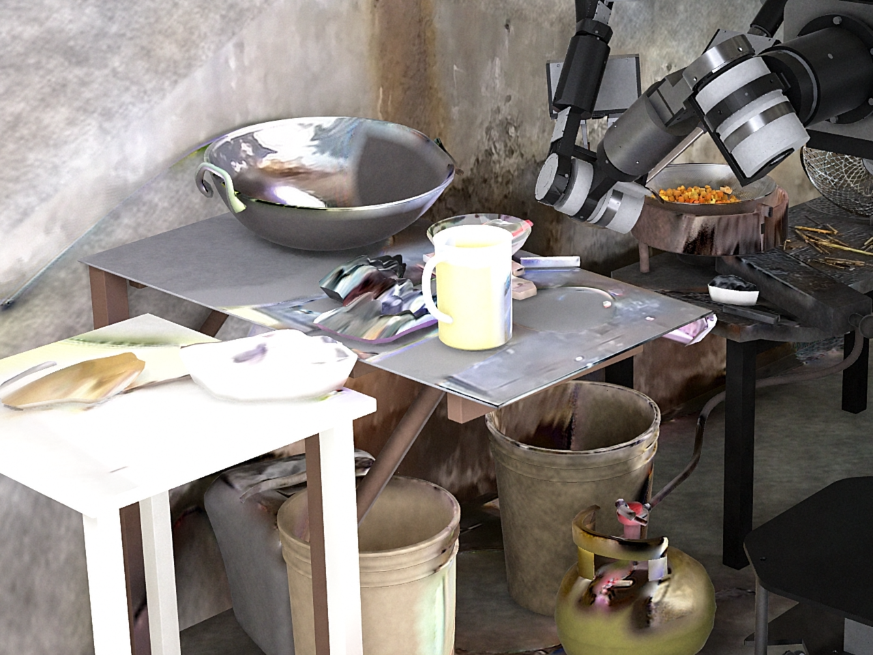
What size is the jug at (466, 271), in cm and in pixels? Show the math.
Actual size ~ 19.0 cm
Edge pixels: (466, 349), (467, 225)
Size in pixels = sqrt((467 - 466)**2 + (349 - 225)**2) = 124 px
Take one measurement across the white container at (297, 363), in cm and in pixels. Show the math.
Actual size ~ 24.0 cm
Edge pixels: (193, 380), (356, 354)
Size in pixels = sqrt((356 - 193)**2 + (380 - 354)**2) = 165 px
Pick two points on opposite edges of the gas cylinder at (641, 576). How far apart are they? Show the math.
Actual size ~ 24.4 cm
Edge pixels: (563, 576), (709, 576)
Size in pixels = 709 - 563 = 146 px
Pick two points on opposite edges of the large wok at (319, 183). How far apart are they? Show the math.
Actual size ~ 41.4 cm
Edge pixels: (195, 183), (449, 183)
Size in pixels = 449 - 195 = 254 px
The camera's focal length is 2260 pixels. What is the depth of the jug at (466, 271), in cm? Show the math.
Distance = focal length * actual size / size in pixels = 2260 * 19.0 / 124 = 346.3 cm
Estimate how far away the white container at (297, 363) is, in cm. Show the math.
Distance = focal length * actual size / size in pixels = 2260 * 24.0 / 165 = 328.7 cm
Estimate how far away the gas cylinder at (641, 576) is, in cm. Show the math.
Distance = focal length * actual size / size in pixels = 2260 * 24.4 / 146 = 377.7 cm
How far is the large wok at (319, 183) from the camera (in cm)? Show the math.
Distance = focal length * actual size / size in pixels = 2260 * 41.4 / 254 = 368.4 cm
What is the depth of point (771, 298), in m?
4.07
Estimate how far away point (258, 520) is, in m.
3.83
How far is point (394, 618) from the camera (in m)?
3.57
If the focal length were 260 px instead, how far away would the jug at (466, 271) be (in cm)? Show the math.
Distance = focal length * actual size / size in pixels = 260 * 19.0 / 124 = 39.8 cm
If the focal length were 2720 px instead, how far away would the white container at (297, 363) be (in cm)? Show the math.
Distance = focal length * actual size / size in pixels = 2720 * 24.0 / 165 = 395.6 cm
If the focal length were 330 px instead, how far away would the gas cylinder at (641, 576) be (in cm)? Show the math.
Distance = focal length * actual size / size in pixels = 330 * 24.4 / 146 = 55.2 cm
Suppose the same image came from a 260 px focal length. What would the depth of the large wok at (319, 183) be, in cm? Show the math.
Distance = focal length * actual size / size in pixels = 260 * 41.4 / 254 = 42.4 cm
